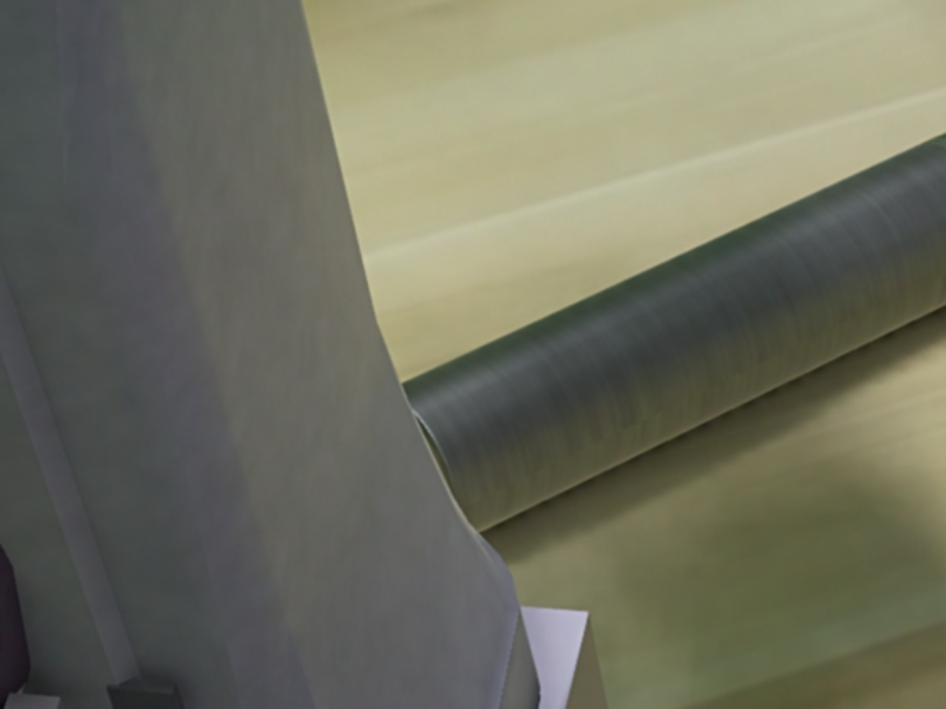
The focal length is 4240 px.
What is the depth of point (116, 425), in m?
0.370
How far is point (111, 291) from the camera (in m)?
0.357
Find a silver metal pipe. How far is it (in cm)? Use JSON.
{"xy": [914, 234], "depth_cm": 84.6}
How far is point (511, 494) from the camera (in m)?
0.798
